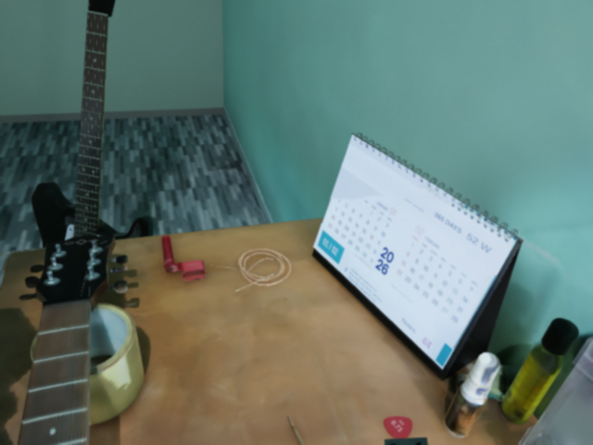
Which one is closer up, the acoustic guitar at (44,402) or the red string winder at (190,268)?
acoustic guitar
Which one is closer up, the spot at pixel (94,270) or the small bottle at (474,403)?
small bottle at (474,403)
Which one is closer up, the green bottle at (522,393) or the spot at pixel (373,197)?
green bottle at (522,393)
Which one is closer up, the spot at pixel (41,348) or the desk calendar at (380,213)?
spot at pixel (41,348)
